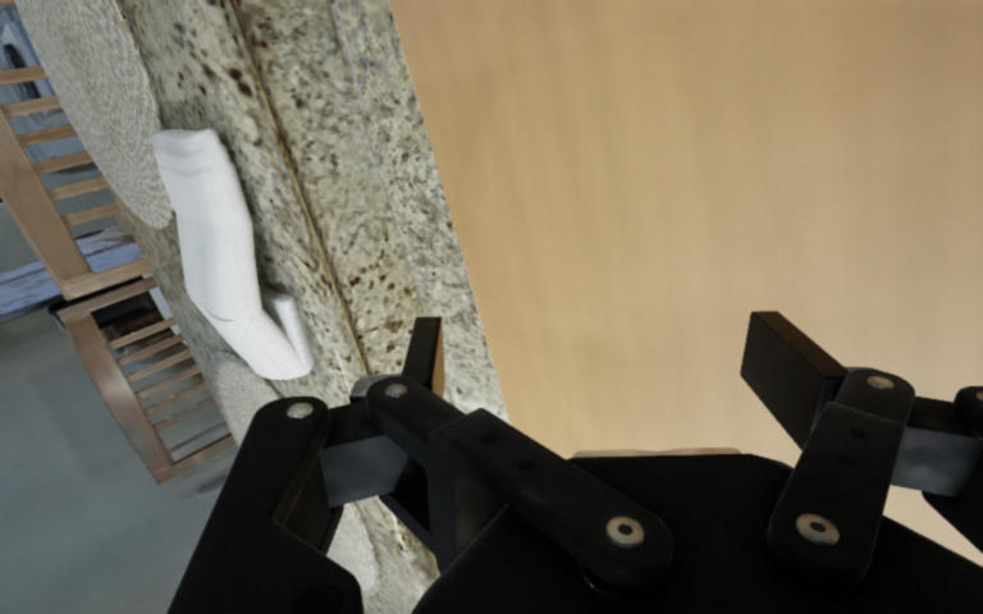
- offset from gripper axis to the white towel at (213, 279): 257 millimetres left, 85 millimetres down
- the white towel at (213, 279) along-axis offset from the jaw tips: 275 millimetres
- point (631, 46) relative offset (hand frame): 38 millimetres right, 84 millimetres up, 138 millimetres forward
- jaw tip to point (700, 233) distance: 141 millimetres
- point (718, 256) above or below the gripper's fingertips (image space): above
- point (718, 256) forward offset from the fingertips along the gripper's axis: 112 millimetres
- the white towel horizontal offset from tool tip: 257 millimetres left
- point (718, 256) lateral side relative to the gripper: right
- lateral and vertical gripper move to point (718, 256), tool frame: 86 millimetres right, 14 millimetres down
